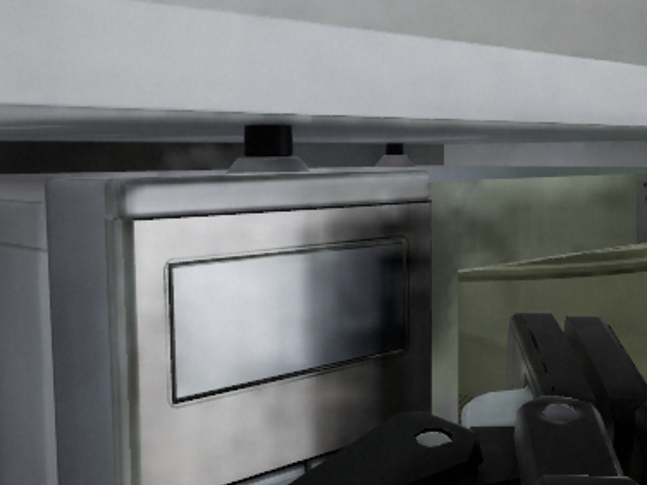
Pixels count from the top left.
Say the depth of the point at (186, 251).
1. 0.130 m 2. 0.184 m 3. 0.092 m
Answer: 2
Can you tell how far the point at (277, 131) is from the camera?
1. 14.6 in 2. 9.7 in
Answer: 2
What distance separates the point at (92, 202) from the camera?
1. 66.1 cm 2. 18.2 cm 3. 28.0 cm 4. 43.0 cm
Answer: 2
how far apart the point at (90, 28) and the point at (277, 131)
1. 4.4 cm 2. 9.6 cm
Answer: 2
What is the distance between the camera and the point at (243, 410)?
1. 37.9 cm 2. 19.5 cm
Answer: 2
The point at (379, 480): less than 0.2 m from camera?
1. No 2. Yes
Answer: 2
